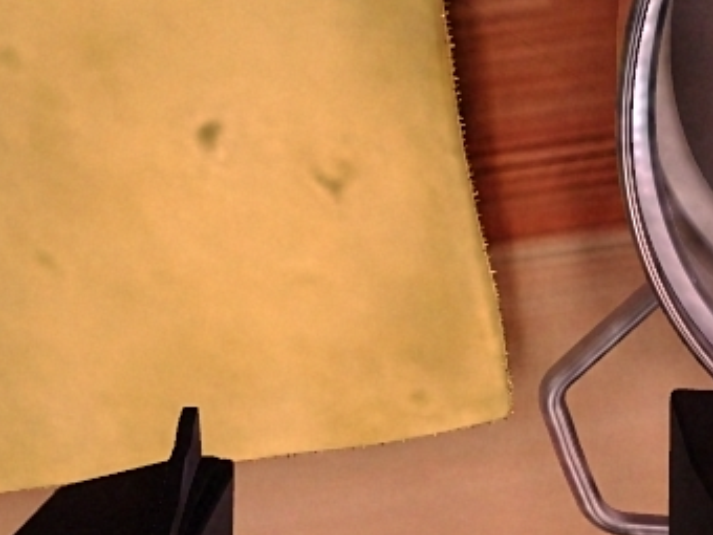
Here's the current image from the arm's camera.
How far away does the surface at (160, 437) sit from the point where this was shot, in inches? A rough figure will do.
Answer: ~6 inches
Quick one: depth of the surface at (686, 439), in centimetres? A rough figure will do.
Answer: ~7 centimetres
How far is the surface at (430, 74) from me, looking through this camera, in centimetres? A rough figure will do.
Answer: ~13 centimetres
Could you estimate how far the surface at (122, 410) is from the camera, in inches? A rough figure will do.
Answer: ~6 inches
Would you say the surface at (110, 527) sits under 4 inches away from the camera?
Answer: yes
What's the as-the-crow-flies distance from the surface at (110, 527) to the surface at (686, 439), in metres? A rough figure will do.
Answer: ~0.03 metres
